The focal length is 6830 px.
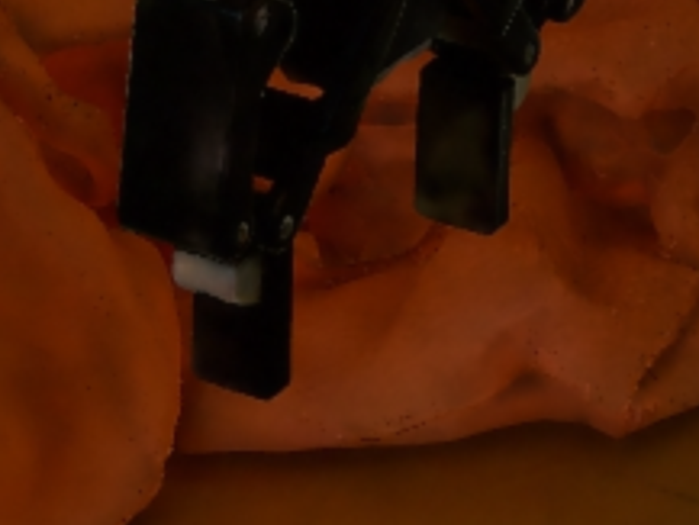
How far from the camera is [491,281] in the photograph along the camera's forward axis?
5.680 ft

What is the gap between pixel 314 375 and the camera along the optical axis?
174.0cm

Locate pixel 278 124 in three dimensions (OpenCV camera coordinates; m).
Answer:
(-0.015, -0.029, 1.452)

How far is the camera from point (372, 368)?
173.6 cm

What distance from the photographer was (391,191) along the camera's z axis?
1.784 meters

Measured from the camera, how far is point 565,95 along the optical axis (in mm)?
1777

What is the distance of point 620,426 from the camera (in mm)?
1722

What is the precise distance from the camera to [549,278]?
1.725 metres

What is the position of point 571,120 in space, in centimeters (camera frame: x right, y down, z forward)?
(5.8, -3.7, 178.0)

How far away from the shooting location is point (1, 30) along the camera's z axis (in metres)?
1.721

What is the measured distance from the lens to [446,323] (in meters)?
1.730
